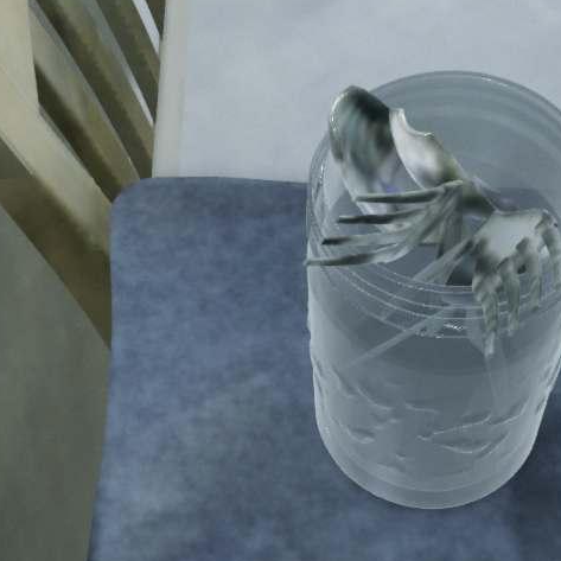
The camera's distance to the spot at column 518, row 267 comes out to 0.245m.
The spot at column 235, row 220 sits 0.459m from the camera.
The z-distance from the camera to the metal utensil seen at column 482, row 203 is 0.283m.
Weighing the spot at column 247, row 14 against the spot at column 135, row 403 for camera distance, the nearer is the spot at column 135, row 403.
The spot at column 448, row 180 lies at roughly 0.277m from the camera.
